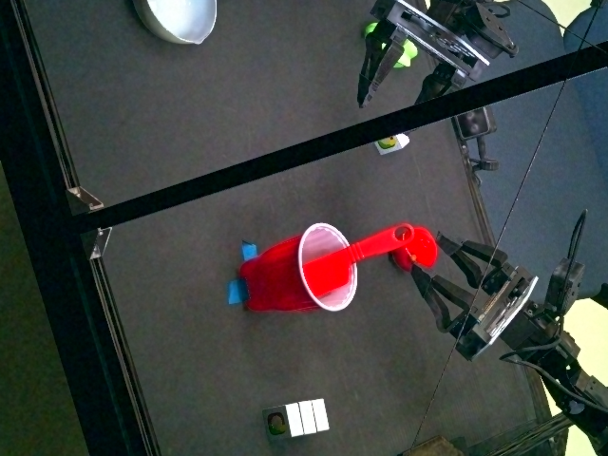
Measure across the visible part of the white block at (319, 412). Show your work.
True span ≈ 3.6 cm
Edge pixels: (317, 399), (322, 431)
Apparent span = √((322 − 317)² + (431 − 399)²) = 32 px
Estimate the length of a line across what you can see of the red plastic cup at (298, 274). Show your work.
True span ≈ 8.5 cm
Edge pixels: (297, 235), (299, 311)
Apparent span = √((299 − 297)² + (311 − 235)²) = 76 px
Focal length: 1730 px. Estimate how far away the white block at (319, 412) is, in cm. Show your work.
Depth = focal length × true span ÷ apparent span = 1730 × 3.6 ÷ 32 = 194.6 cm
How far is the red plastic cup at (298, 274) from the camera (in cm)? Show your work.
Depth = focal length × true span ÷ apparent span = 1730 × 8.5 ÷ 76 = 193.5 cm
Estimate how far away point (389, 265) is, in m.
2.198
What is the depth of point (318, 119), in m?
2.156
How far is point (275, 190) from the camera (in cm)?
206.4
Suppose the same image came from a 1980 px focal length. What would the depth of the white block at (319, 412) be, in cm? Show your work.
Depth = focal length × true span ÷ apparent span = 1980 × 3.6 ÷ 32 = 222.8 cm
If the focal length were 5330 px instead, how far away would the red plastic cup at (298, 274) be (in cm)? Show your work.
Depth = focal length × true span ÷ apparent span = 5330 × 8.5 ÷ 76 = 596.1 cm
